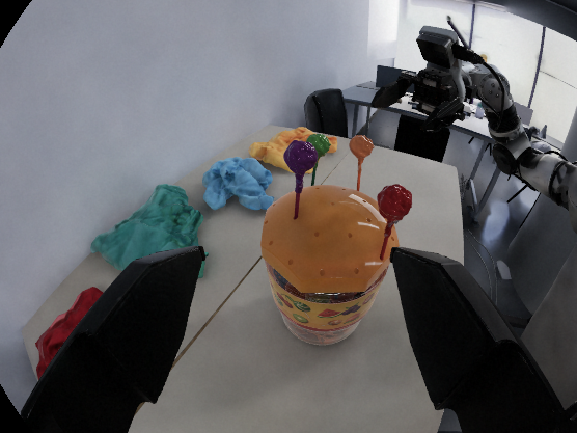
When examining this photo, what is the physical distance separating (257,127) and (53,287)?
0.975 metres

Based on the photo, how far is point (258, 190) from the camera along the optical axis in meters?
0.601

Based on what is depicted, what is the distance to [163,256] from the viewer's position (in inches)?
2.37

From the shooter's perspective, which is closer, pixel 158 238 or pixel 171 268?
pixel 171 268

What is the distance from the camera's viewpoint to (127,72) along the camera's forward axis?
1.436ft

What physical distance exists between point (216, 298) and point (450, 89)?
0.481 metres

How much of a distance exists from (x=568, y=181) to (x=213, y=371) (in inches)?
23.14

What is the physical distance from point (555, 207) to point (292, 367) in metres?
1.638

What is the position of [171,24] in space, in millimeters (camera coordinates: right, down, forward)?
(-344, -541, 472)

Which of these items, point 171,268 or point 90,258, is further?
point 90,258

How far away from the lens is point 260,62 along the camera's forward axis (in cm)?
86.8

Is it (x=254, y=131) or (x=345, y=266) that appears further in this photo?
(x=254, y=131)

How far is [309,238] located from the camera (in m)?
0.213

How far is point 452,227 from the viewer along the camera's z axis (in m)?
0.499

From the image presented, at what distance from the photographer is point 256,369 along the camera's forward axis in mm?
308

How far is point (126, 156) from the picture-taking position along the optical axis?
53.3 cm

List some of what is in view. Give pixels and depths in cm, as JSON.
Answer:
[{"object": "light blue cloth", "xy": [221, 184], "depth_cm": 63.2}, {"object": "red lollipop", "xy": [397, 195], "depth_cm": 16.0}, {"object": "purple lollipop", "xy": [298, 154], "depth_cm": 17.7}, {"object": "orange lollipop", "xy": [364, 147], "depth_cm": 24.1}]

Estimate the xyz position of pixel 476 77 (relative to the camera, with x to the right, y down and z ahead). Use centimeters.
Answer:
(26.6, -20.2, 22.6)
